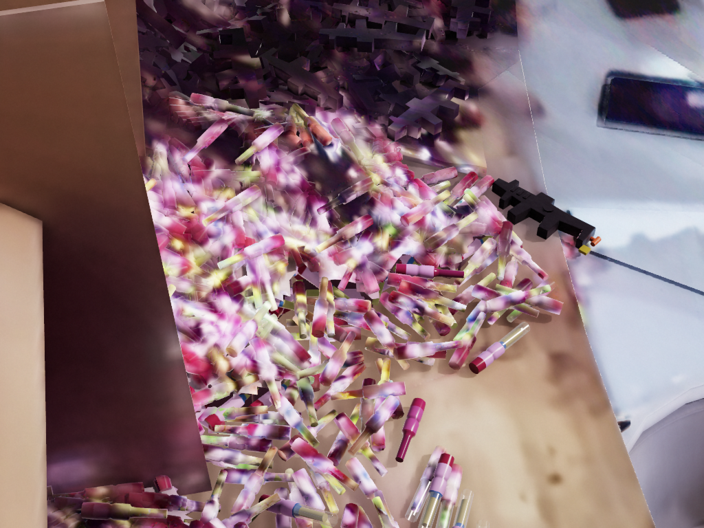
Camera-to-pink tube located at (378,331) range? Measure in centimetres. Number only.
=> 94.7
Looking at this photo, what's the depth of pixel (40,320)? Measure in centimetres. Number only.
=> 61.4
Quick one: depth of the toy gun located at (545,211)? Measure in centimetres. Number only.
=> 106.9
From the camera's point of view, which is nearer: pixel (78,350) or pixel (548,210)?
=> pixel (78,350)
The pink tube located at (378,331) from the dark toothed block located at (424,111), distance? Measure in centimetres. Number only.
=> 28.2
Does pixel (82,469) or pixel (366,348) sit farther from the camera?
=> pixel (366,348)
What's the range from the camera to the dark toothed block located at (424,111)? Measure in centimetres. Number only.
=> 114.4
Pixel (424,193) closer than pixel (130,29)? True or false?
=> false
